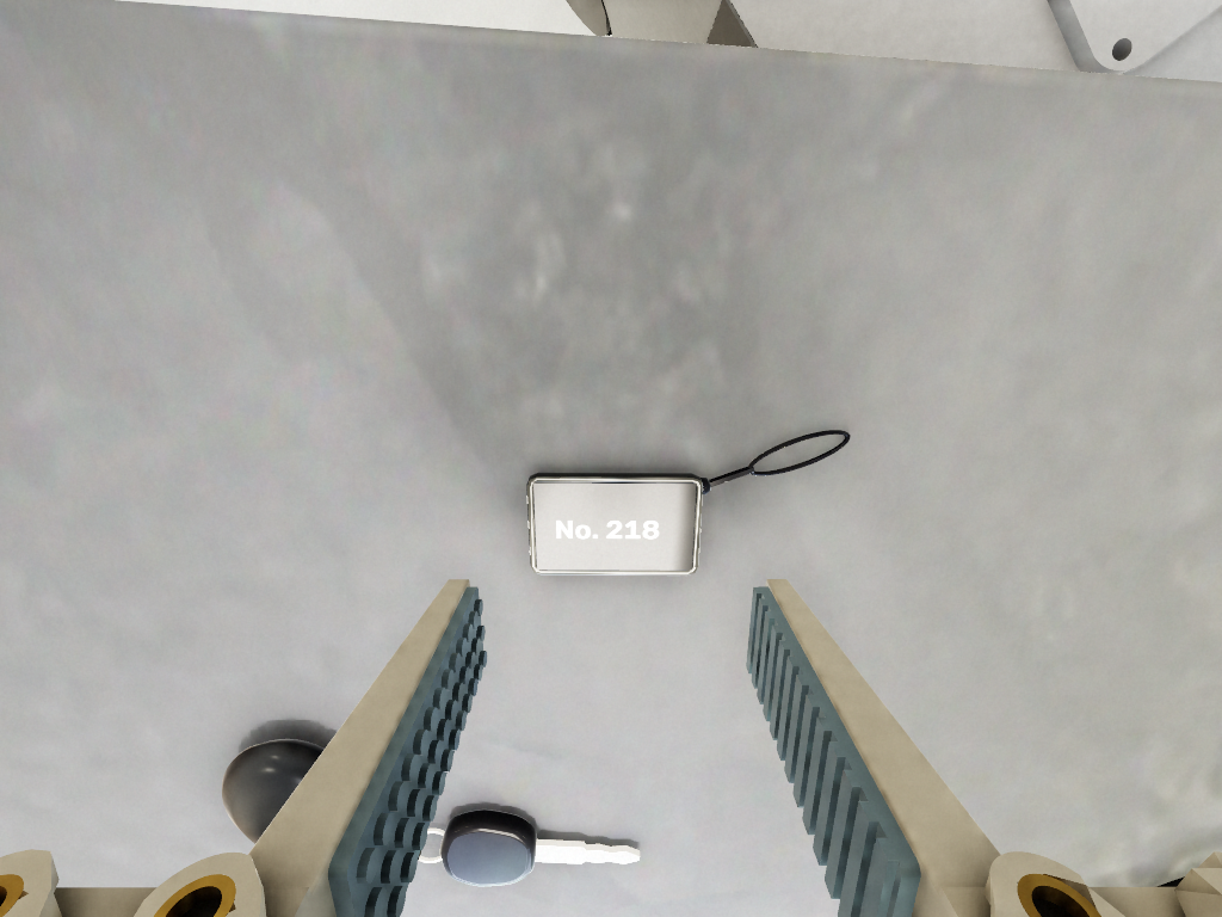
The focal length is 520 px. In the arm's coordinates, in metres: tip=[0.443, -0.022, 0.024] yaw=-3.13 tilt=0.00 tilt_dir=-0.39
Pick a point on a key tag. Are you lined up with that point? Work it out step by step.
Key tag: pixel (635, 543)
Going straight down, the gripper lands at: (616, 548)
Gap right in the picture ≈ 0.005 m
Gap up in the picture ≈ 0.002 m
Picture right, in the arm's axes = (cos(yaw), sin(yaw)) = (cos(-3.13), sin(-3.13)) = (-1.000, -0.012)
Picture up, in the arm's axes = (-sin(yaw), cos(yaw)) = (0.012, -1.000)
Move = gap right * picture right + gap up * picture up = 0.005 * (-1.000, -0.012) + 0.002 * (0.012, -1.000) = (-0.005, -0.002) m
New position = tip + move = (0.443, -0.022) + (-0.005, -0.002) = (0.438, -0.024) m
Distance to move = sqrt((-0.005)^2 + (-0.002)^2) = 0.005 m
Lined up (within 0.02 m)? 0.005 < 0.02, so yes
